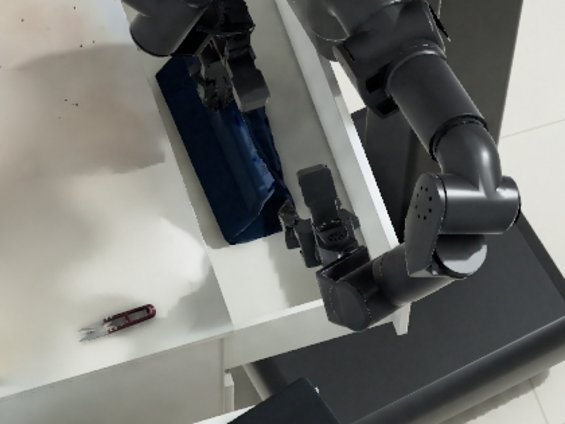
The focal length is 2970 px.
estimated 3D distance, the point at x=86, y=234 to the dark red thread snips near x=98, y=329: 15 centimeters
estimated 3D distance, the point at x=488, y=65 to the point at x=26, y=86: 72 centimeters
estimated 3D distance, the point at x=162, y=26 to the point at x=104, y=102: 28 centimeters
